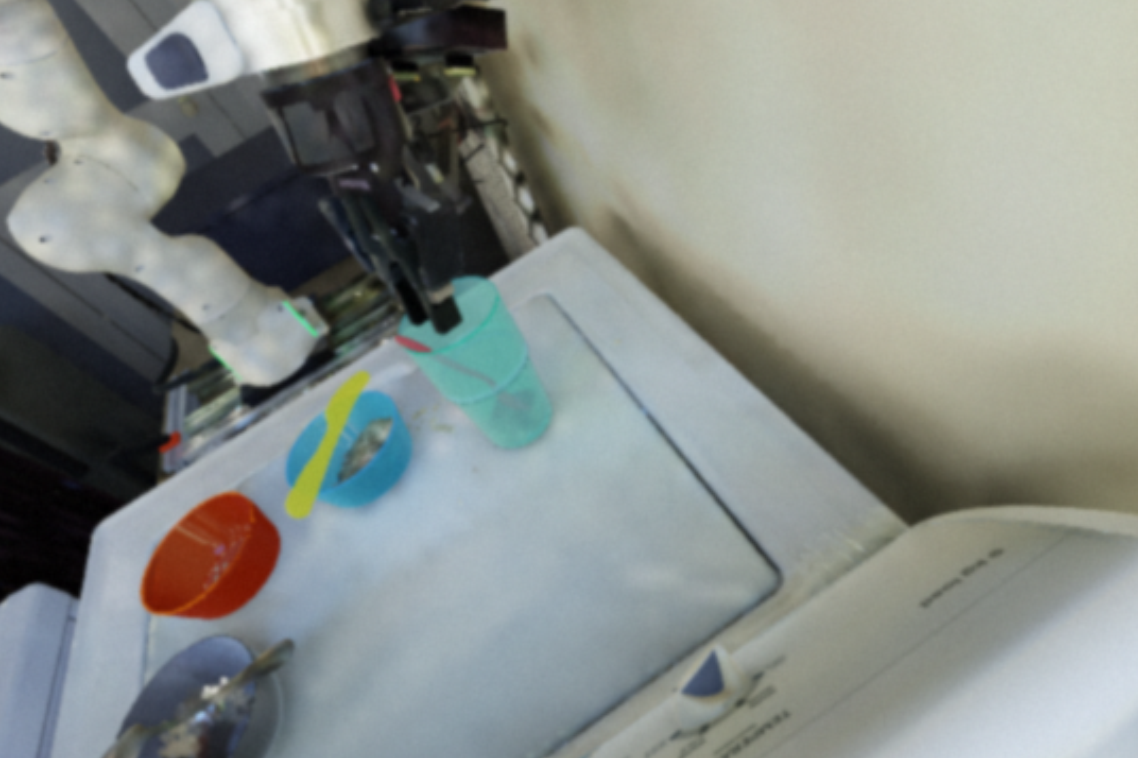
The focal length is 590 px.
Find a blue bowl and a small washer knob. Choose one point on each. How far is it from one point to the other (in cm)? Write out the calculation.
Blue bowl: at (393, 470), depth ≈ 54.8 cm
Small washer knob: at (708, 680), depth ≈ 27.2 cm
Difference across the image ≈ 25.4 cm
Depth difference = 54.8 − 27.2 = 27.6 cm
Straight-line distance = √(difference across the image² + depth difference²) = √(25.4² + 27.6²) = 37.5 cm
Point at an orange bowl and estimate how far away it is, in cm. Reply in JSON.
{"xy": [226, 559], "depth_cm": 58.3}
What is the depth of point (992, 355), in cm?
31.5
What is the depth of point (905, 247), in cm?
32.6
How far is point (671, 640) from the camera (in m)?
0.397
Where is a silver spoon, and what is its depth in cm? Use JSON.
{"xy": [124, 752], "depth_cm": 39.7}
